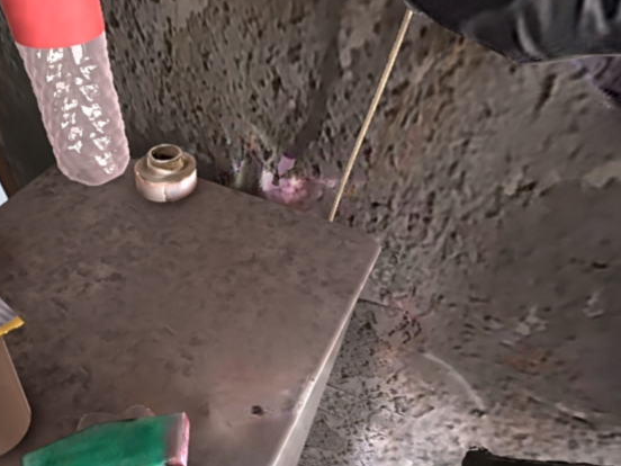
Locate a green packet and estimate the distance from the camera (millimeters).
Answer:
[106,462], 112 millimeters

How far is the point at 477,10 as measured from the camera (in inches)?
9.66

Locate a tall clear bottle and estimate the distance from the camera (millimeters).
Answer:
[75, 111], 319 millimeters

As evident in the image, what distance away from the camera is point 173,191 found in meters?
0.360

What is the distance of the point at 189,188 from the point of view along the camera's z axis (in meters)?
0.372

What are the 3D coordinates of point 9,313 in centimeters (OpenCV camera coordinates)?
(-12.8, 3.3, 15.6)

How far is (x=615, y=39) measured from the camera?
0.237 metres

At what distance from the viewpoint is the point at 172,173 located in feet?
1.186

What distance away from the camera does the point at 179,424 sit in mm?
126

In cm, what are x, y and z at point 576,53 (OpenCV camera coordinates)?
(11.4, -7.6, 24.5)

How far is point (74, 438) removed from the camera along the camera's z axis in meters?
0.115

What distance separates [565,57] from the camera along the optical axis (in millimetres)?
252
